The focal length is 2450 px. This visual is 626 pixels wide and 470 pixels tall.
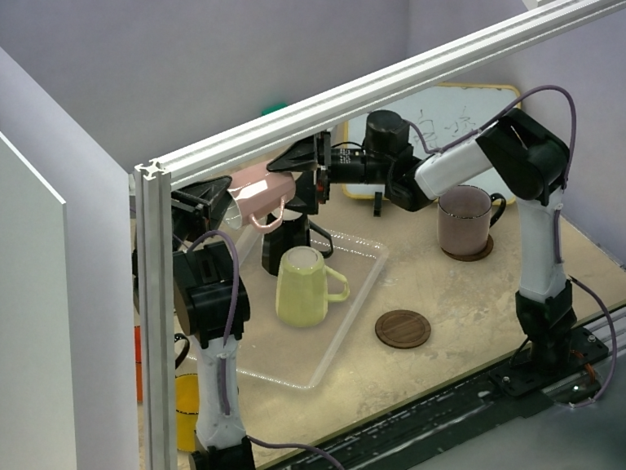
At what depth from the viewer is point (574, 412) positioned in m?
3.826

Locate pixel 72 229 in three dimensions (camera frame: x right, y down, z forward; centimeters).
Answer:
(-28.6, -0.6, 292.0)

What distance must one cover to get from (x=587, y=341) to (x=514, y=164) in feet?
1.378

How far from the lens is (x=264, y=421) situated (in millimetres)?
3805

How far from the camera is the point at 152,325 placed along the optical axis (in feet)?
9.361

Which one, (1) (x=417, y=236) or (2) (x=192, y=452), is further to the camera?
(1) (x=417, y=236)

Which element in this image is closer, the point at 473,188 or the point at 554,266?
the point at 554,266

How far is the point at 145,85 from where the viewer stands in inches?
164.32

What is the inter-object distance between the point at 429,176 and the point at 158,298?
1.054m

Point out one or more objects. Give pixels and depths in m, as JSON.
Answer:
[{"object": "light green cup", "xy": [293, 293], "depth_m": 3.928}, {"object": "light purple cup", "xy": [466, 234], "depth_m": 4.073}, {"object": "pink cup", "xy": [252, 182], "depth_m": 3.817}]

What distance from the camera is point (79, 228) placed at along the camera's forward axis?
290.2 centimetres

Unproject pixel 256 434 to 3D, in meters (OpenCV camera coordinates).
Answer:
(-0.087, 0.307, 3.782)

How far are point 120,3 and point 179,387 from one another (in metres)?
0.684

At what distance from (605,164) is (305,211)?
54.8 centimetres

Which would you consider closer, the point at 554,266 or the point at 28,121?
the point at 28,121

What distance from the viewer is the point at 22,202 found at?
2.789m

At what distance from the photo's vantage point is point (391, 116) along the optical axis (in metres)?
3.853

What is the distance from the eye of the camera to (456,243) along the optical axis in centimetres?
408.9
